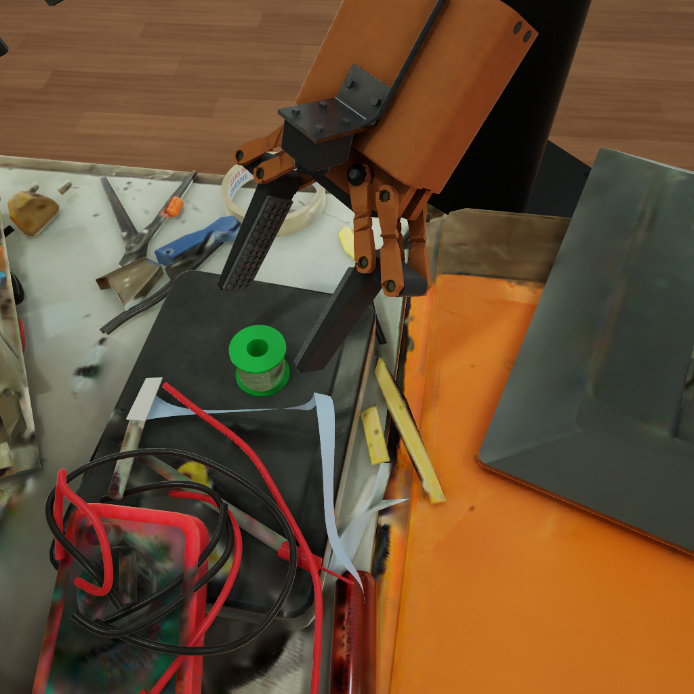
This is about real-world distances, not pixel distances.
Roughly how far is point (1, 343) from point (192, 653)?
247 millimetres

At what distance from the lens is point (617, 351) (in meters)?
0.403

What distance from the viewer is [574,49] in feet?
2.184

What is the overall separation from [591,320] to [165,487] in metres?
0.292

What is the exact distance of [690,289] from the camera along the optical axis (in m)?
0.430

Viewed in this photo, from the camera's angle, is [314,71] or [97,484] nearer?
[314,71]

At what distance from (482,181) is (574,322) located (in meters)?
0.392

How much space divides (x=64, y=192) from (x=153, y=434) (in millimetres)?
268

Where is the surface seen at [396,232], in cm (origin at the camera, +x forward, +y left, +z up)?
(29.2, -2.3, 5.3)

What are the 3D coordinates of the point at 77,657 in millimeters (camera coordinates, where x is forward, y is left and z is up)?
(293, 126, -145)

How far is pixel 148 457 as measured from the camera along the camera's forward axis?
36.5 centimetres

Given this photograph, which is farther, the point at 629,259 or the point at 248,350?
the point at 629,259

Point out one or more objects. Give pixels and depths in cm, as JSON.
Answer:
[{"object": "green solder wire spool", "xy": [260, 347], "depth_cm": 38.5}, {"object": "pale blue flat ribbon", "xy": [327, 413], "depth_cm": 32.0}, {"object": "red multimeter", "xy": [134, 573], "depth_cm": 29.6}, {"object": "long yellow strip", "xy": [394, 398], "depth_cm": 42.8}]

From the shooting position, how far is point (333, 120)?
28.0 cm

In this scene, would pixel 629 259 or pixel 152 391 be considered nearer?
pixel 152 391

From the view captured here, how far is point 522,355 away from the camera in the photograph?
43.2cm

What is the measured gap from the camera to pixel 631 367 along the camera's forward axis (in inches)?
15.60

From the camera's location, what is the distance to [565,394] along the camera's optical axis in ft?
1.287
